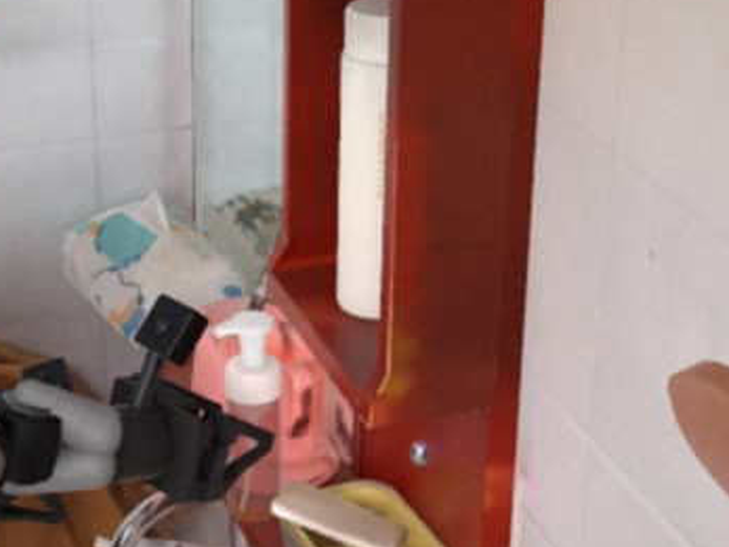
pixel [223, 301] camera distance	165 centimeters
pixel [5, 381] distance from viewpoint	187 centimeters
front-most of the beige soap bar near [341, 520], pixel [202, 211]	the beige soap bar near [341, 520]
